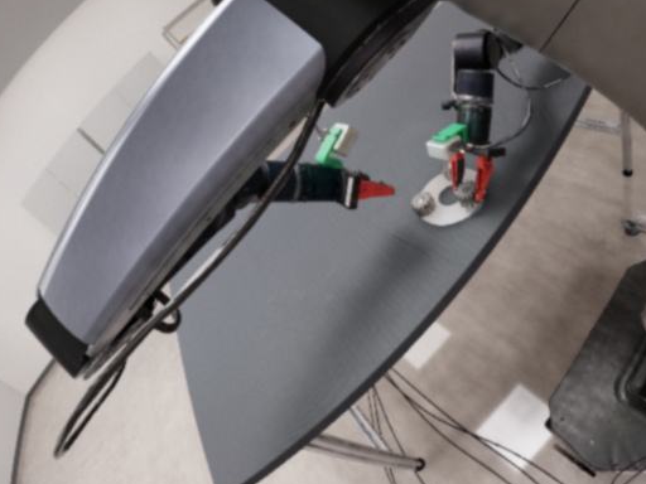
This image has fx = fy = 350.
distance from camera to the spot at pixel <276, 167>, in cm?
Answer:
45.9
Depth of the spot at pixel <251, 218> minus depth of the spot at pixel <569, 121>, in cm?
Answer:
-33.9
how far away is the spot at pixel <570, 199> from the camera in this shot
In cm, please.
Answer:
135.0
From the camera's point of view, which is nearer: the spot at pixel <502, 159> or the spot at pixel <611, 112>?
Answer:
spot at pixel <502, 159>
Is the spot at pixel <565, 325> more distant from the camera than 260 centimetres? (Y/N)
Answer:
N
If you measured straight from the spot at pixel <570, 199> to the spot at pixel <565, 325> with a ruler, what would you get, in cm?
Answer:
61.3
